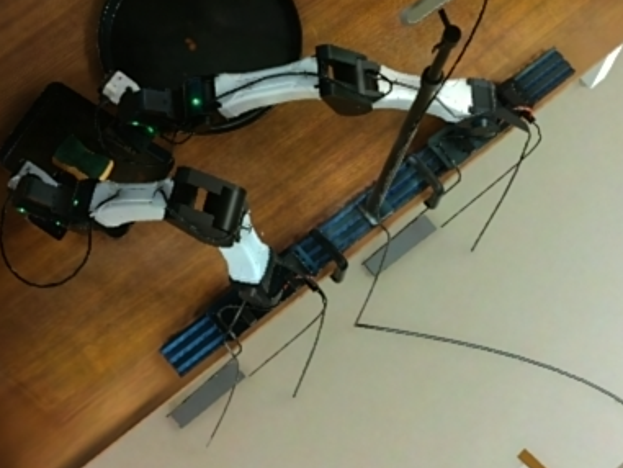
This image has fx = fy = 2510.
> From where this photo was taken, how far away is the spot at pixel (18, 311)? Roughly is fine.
14 feet.
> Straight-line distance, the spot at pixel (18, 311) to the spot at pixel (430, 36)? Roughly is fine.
3 feet.
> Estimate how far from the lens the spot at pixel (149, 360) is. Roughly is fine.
14 feet.
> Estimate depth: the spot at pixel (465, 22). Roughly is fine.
15 feet.
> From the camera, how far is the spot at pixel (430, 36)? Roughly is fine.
15 feet.
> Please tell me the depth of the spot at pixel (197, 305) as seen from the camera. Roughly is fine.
14 feet.
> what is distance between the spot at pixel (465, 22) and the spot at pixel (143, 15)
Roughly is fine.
2 feet.
